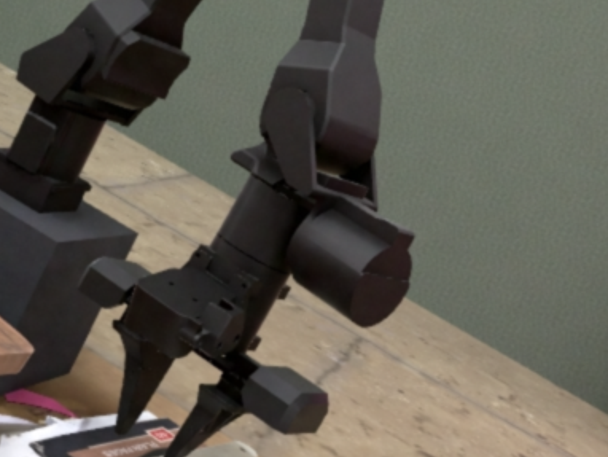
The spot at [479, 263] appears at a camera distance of seven feet.
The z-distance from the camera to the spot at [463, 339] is seven feet.
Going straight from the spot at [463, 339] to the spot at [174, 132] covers two feet.
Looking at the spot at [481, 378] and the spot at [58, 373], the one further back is the spot at [481, 378].
